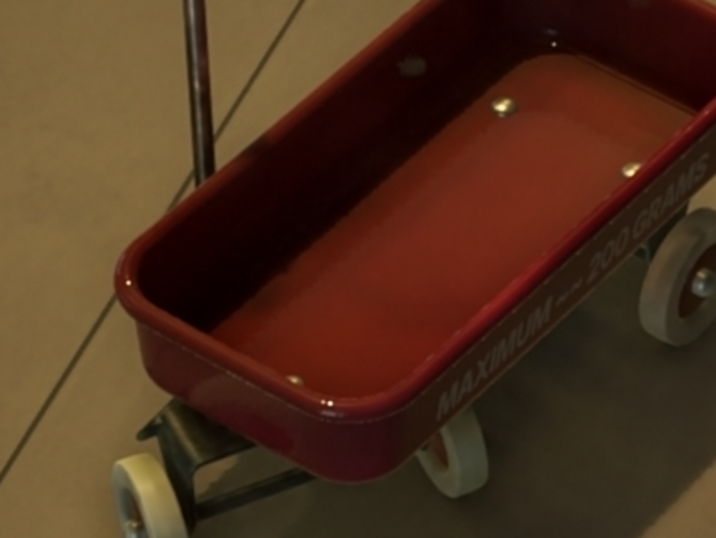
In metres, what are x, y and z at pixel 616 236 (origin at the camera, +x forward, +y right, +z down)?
(0.660, 0.036, -0.005)

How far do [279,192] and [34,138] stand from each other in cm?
6.6

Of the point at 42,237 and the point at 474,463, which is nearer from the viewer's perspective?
the point at 474,463

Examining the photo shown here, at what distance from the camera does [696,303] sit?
27.17 inches

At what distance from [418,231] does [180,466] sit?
5.4 cm

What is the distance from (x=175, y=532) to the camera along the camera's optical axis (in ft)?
2.109

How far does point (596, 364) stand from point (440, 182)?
0.036m

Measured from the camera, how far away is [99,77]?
28.82 inches

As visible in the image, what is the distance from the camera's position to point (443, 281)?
0.666 metres

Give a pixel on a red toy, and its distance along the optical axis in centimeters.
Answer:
(391, 330), 65.9 centimeters

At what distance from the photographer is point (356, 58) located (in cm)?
67.5

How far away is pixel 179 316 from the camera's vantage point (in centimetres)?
66.0

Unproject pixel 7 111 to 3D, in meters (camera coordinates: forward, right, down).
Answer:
(0.726, -0.054, -0.024)

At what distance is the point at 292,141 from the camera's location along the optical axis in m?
0.667

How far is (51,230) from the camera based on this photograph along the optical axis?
27.88 inches

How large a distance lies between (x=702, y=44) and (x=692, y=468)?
62mm
